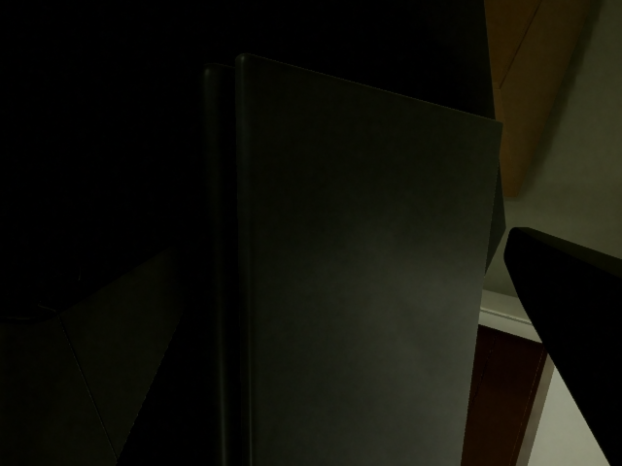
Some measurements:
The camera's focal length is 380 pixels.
Q1. what is distance of the laptop at [323, 369] to the camera
Use cm.
A1. 13.5

Q2. dist the surface at [144, 258] to the laptop at [323, 369]? Use cm.
A2. 8.0

Q3. Figure out the depth difference between the surface at [549, 183] and the closer surface at [151, 115]
Use cm.
A3. 116.2

